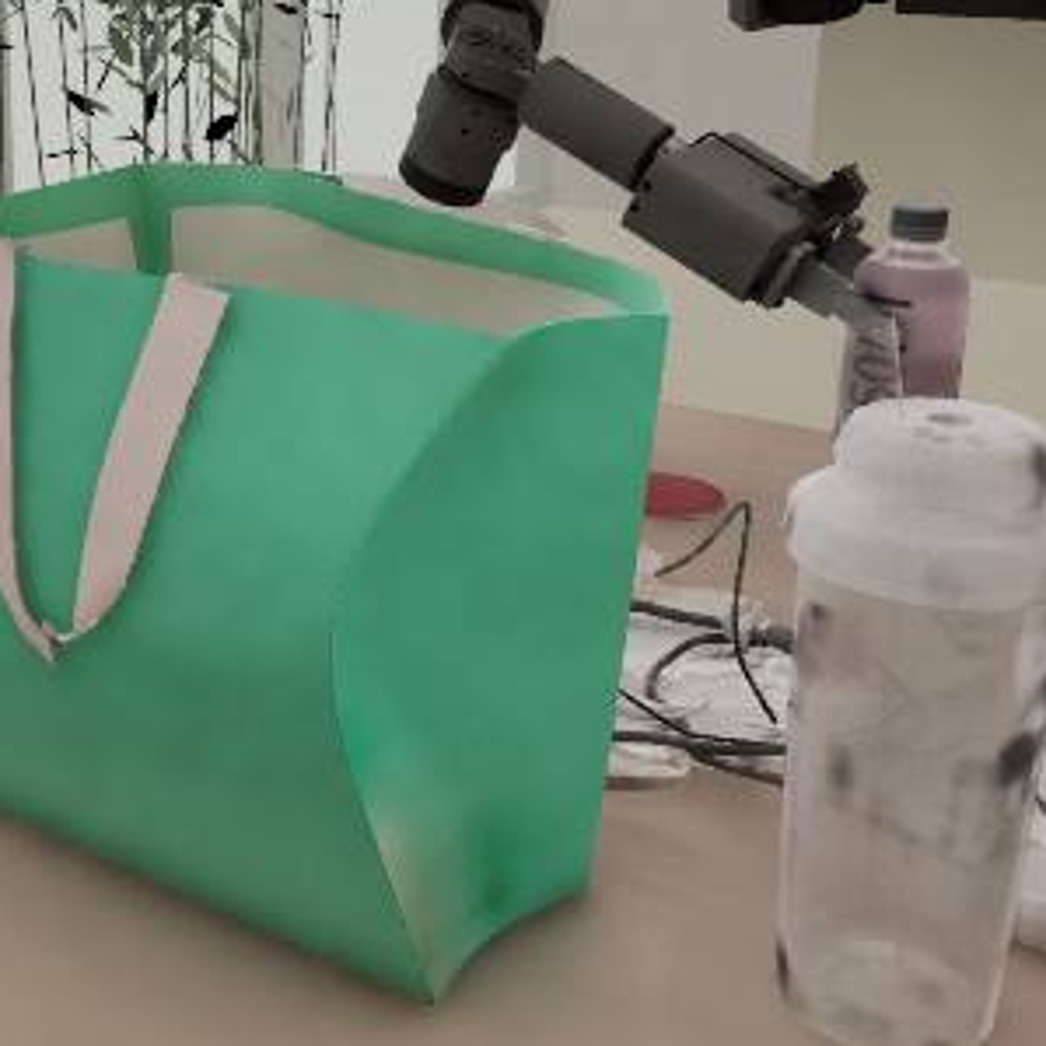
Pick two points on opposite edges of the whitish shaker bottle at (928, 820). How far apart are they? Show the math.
Physical size ≈ 7.5 cm
Edge pixels: (784, 802), (1028, 834)
Apparent size = √((1028 - 784)² + (834 - 802)²) = 246 px
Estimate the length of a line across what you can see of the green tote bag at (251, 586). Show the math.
Physical size ≈ 28.0 cm
Edge pixels: (208, 902), (309, 168)
Apparent size = √((309 - 208)² + (902 - 168)²) = 741 px
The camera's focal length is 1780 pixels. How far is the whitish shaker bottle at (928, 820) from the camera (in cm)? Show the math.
Depth = focal length × physical size / apparent size = 1780 × 7.5 / 246 = 54.3 cm
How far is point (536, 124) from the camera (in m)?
1.077
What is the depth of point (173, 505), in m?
0.570
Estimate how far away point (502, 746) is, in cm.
60.0
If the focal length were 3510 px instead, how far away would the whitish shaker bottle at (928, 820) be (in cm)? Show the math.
Depth = focal length × physical size / apparent size = 3510 × 7.5 / 246 = 107.0 cm
